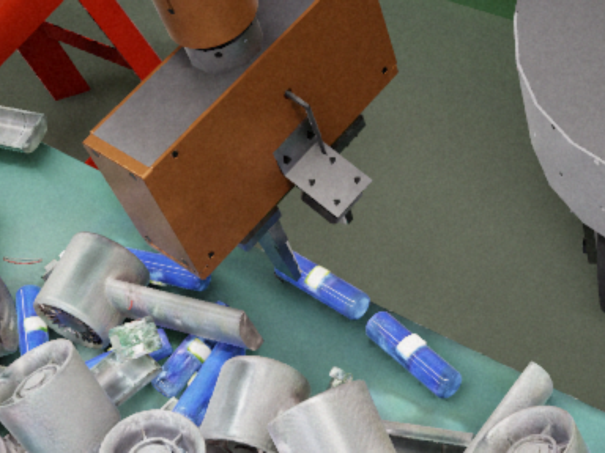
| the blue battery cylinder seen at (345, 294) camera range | 71.0 cm |
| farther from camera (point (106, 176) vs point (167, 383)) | point (167, 383) |
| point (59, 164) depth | 86.2 cm |
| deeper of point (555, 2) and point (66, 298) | point (555, 2) |
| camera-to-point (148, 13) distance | 211.1 cm |
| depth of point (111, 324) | 73.1 cm |
